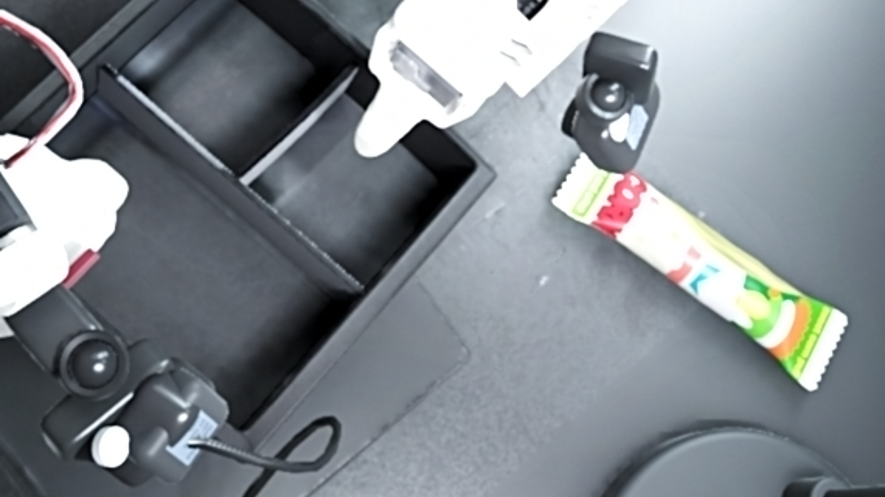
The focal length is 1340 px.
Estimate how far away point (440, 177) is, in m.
0.640
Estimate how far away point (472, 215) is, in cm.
64.4
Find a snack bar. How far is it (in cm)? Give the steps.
Pixel: (626, 207)
Endpoints: (574, 168), (830, 355)
Apparent size = sqrt((830 - 574)**2 + (355 - 168)**2) = 317 px
True size ~ 15.7 cm
Distance from the camera = focal length * true size / apparent size = 1340 * 15.7 / 317 = 66.4 cm
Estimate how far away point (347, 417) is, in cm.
59.6
